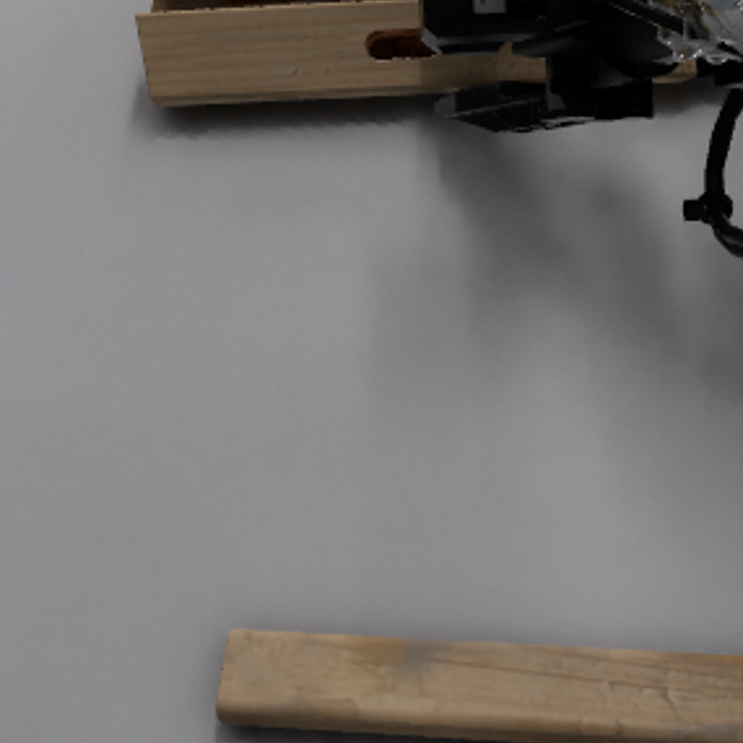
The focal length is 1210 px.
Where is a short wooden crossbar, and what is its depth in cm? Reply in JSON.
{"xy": [679, 705], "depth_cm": 29.7}
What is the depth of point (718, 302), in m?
0.40
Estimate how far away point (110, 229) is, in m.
0.44
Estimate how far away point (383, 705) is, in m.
0.30
